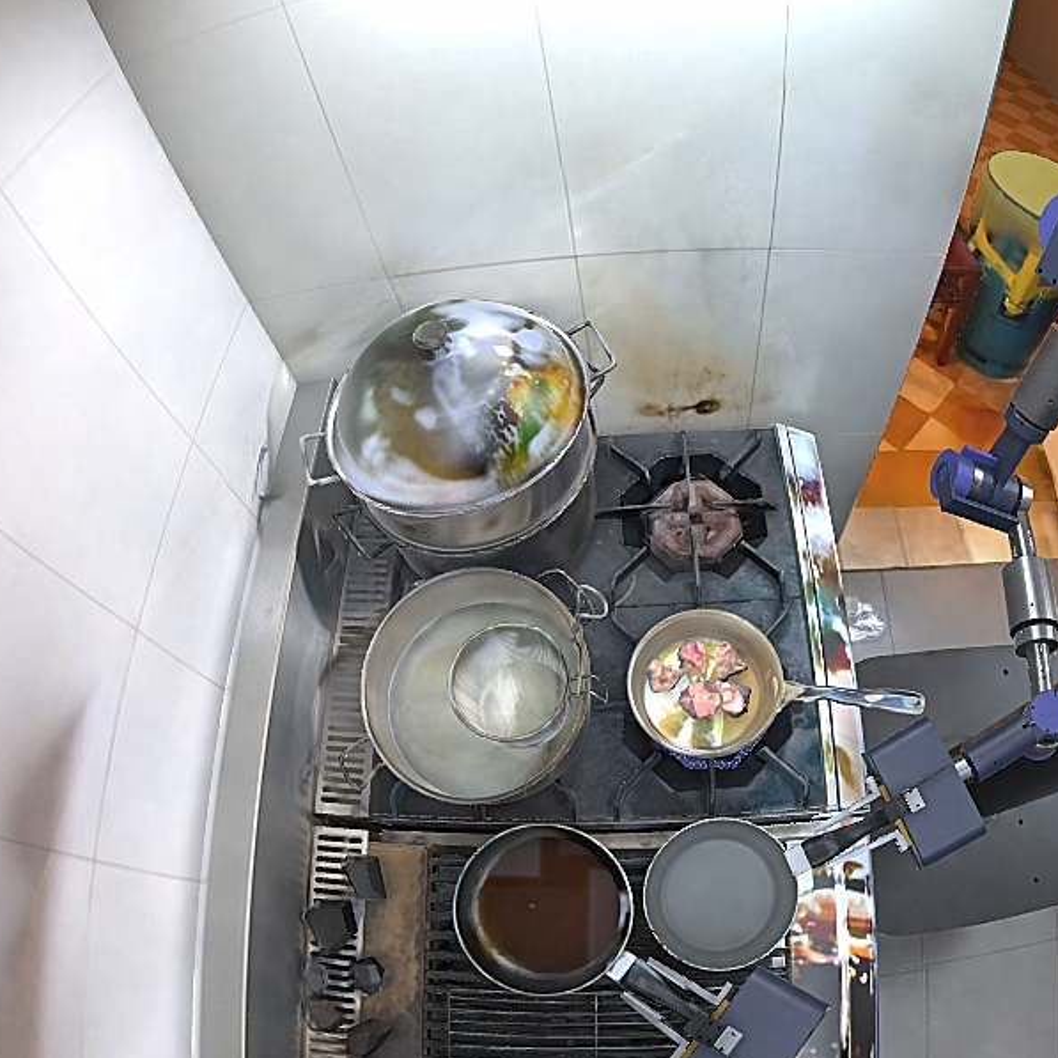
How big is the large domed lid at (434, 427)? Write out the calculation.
True span ~ 29.1 cm
Opposite edges: (366, 496), (542, 321)
Span in pixels = sqrt((542 - 366)**2 + (496 - 321)**2) = 248 px
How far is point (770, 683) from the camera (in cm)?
87.6
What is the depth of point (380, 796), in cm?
91.8
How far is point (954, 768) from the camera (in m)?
0.692
